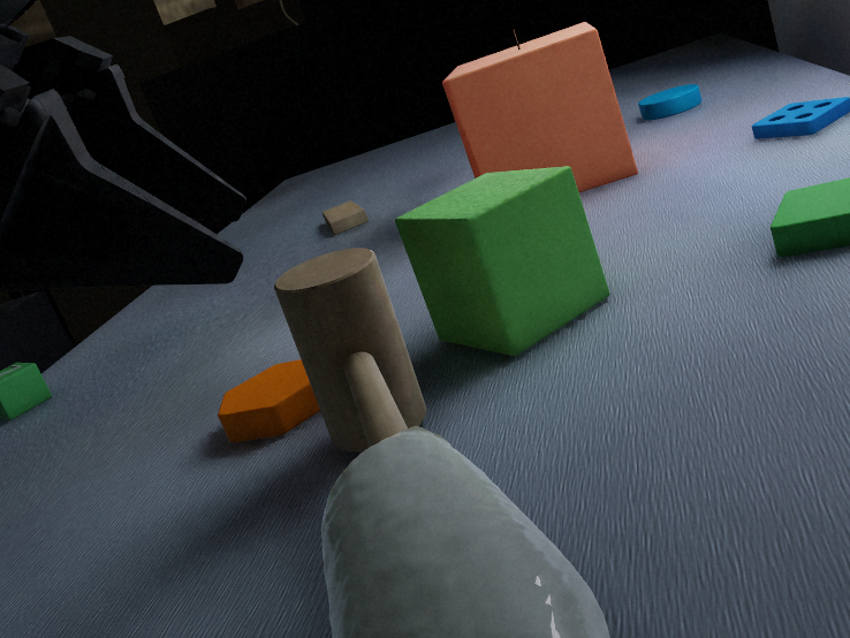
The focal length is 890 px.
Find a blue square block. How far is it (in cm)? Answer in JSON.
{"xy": [786, 118], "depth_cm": 55.1}
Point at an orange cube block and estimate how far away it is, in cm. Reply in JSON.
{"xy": [526, 126], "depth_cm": 57.6}
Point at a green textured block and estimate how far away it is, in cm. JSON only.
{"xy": [500, 270], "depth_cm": 35.8}
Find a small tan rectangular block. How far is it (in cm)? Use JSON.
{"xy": [335, 220], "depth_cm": 72.5}
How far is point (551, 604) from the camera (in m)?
0.147
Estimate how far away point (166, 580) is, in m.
0.290
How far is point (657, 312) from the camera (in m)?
0.362
